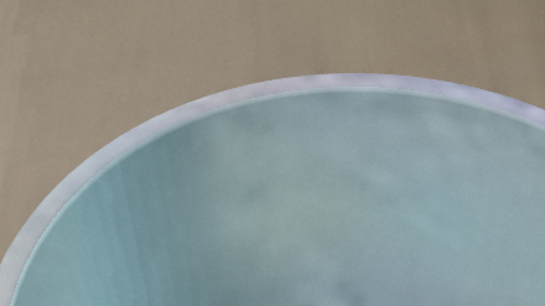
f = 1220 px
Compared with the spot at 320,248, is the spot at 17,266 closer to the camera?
yes
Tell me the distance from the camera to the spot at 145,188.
around 144 mm
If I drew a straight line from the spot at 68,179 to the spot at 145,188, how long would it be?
around 12 mm
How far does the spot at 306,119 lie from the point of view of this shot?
around 150 mm
